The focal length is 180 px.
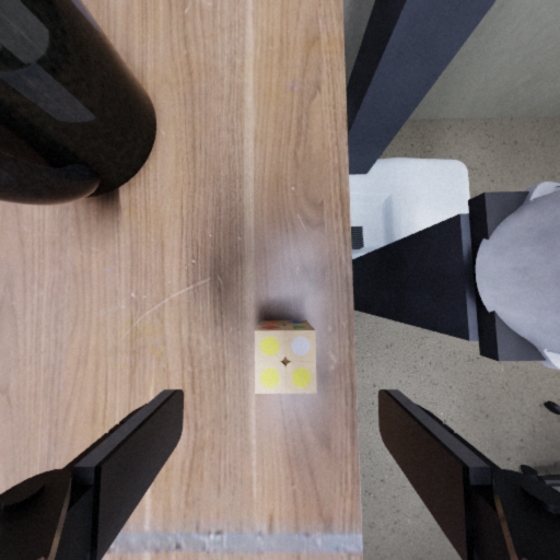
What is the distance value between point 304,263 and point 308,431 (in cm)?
17.6

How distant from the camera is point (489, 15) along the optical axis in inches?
27.21

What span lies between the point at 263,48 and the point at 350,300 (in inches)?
12.13

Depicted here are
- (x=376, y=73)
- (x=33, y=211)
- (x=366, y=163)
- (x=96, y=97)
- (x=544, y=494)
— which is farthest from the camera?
(x=366, y=163)

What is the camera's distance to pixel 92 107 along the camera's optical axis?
0.15 m

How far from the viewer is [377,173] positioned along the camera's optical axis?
2.317 ft

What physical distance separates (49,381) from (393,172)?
100.0 cm

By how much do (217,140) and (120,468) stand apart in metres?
0.26

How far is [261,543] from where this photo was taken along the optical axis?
183 millimetres

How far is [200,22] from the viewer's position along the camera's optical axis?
21.6cm

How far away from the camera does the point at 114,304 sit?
0.20m

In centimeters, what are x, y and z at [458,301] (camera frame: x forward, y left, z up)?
(20.7, -20.3, -2.4)

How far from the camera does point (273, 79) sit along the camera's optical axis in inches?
8.32

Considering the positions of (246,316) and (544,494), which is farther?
(246,316)

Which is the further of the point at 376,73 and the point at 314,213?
the point at 376,73

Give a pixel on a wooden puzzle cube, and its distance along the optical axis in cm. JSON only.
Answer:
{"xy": [292, 349], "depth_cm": 14.6}

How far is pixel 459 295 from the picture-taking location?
8.10 inches

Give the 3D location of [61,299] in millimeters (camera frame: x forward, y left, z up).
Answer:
(198, 236, -21)
